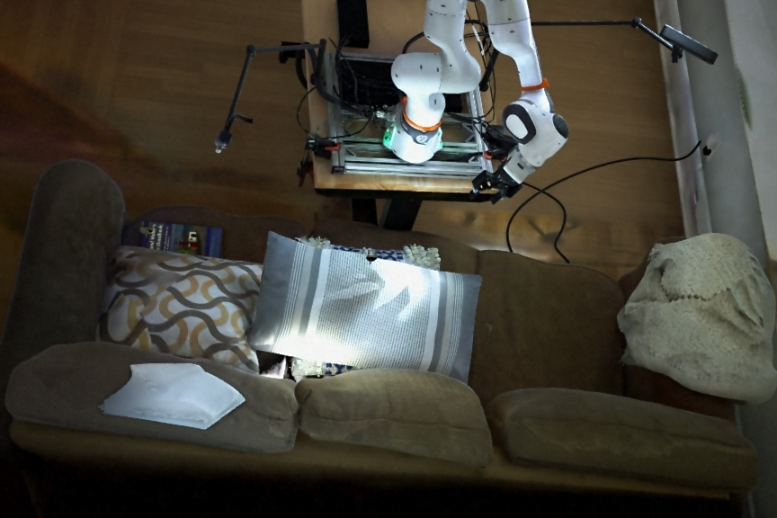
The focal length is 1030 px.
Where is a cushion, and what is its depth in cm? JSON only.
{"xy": [458, 429], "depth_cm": 265.3}
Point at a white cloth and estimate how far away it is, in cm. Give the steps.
Pixel: (154, 397)
Edges: (125, 385), (241, 403)
Span in the image = √((241 - 125)² + (403 - 385)²) = 117 px
Real span ≈ 27.6 cm
Distance from the camera = focal length × real span / span in the image = 1030 × 27.6 / 117 = 243.0 cm
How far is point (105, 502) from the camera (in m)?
2.861
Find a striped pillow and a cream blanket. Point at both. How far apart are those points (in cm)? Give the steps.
Striped pillow: at (425, 331), depth ≈ 294.8 cm
Cream blanket: at (714, 331), depth ≈ 306.0 cm
Difference in the image plane ≈ 85.1 cm
Depth difference = 306.0 - 294.8 = 11.2 cm
Total distance = √(difference in the image plane² + depth difference²) = √(85.1² + 11.2²) = 85.8 cm
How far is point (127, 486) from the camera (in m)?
2.750
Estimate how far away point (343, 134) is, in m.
3.168
